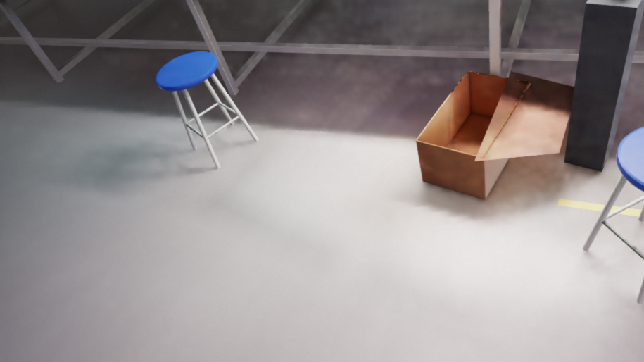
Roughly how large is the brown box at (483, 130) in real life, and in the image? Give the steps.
Physical size ≈ 49.4 cm
Edge pixels: (432, 117), (559, 151)
Size in the image = √((559 - 432)² + (151 - 117)²) = 131 px
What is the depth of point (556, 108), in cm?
188.5
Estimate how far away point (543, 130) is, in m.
1.808
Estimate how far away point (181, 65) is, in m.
2.164
